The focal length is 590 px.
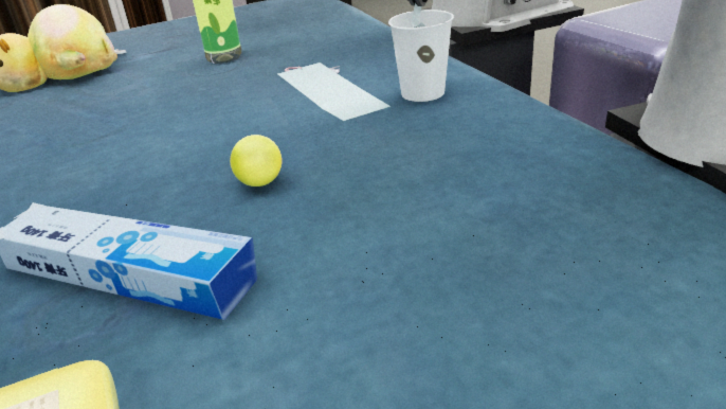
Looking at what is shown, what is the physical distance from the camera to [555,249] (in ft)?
1.518

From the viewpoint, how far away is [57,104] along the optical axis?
0.850m

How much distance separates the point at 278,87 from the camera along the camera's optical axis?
2.692 feet

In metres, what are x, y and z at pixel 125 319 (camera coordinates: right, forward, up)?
(-0.179, 0.428, -0.086)

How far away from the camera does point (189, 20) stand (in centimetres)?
121.6

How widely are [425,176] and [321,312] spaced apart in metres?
0.205

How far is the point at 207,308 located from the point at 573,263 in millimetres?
269

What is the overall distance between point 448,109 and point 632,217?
0.886 ft

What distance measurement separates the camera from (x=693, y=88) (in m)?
0.516

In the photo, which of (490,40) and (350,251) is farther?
(490,40)

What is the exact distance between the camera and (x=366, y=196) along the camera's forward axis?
0.551m

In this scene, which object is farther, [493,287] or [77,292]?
[77,292]

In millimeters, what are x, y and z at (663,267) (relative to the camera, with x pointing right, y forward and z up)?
(210, 436, -44)

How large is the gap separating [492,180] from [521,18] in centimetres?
46.0

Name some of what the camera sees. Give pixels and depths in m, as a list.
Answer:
- paper tag (346, 93): 0.774 m
- yellow plush toy (72, 34): 0.897 m
- yellow ball (255, 162): 0.551 m

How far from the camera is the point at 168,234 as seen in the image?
0.457 metres

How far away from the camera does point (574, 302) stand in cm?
41.2
